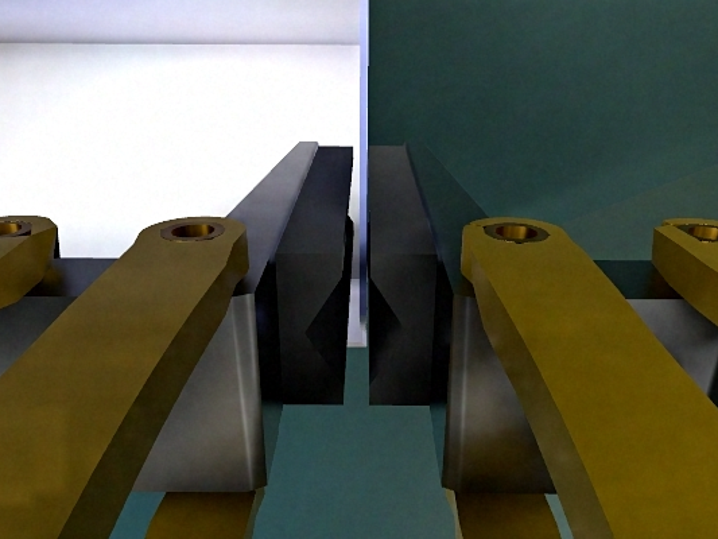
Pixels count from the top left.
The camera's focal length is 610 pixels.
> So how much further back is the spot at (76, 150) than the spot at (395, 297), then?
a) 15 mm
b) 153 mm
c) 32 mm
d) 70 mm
b
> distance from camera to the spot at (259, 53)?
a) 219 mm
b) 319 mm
a
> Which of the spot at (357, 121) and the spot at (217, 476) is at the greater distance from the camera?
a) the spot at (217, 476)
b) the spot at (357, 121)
b
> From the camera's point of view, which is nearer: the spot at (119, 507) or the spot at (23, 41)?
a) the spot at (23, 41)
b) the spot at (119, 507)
b
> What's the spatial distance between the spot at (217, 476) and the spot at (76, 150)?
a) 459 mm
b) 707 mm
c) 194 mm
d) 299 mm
c
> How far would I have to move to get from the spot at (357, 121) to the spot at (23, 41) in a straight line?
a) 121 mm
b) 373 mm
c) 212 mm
a
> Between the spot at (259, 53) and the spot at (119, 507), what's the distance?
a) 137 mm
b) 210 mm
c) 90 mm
b
